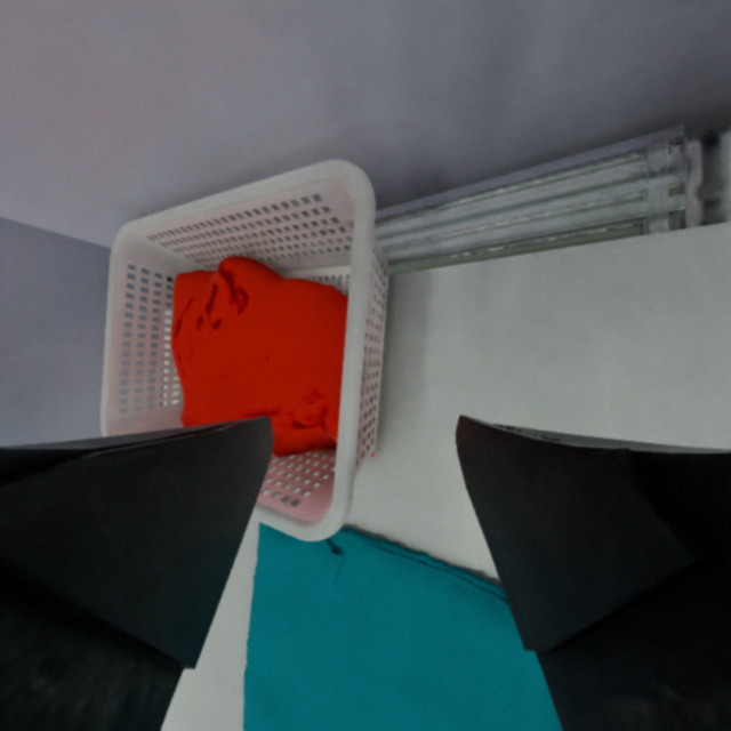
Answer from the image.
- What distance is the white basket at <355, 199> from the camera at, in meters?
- 0.190 meters
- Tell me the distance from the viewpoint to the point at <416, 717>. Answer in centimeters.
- 27.0 centimeters
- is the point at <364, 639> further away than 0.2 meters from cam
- yes
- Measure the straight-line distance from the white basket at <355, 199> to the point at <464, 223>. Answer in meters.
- 0.132 meters
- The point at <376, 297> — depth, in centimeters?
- 25.1 centimeters
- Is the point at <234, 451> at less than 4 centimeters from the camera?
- no
